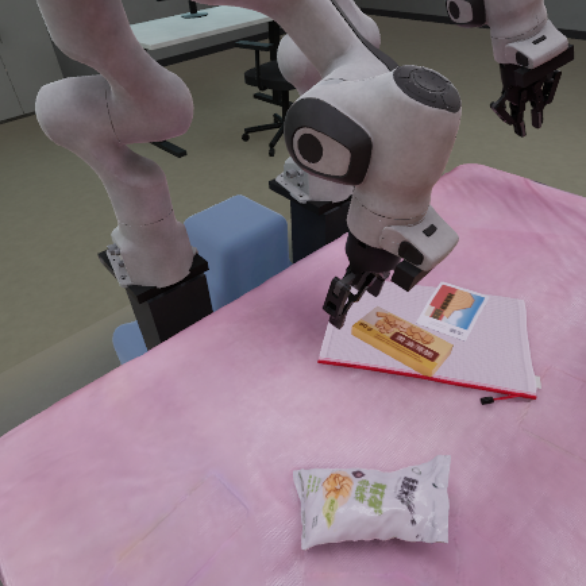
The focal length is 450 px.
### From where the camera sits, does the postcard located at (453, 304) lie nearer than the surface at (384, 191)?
nope

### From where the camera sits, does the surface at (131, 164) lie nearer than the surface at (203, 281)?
yep

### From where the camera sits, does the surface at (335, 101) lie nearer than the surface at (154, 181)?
yep

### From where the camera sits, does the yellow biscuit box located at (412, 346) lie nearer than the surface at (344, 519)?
nope

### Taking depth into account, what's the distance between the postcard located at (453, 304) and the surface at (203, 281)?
51.6 centimetres

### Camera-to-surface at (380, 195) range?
49.8 centimetres

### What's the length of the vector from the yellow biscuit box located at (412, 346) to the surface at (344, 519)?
32.9 centimetres

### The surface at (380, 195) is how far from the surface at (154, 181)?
48.3 centimetres

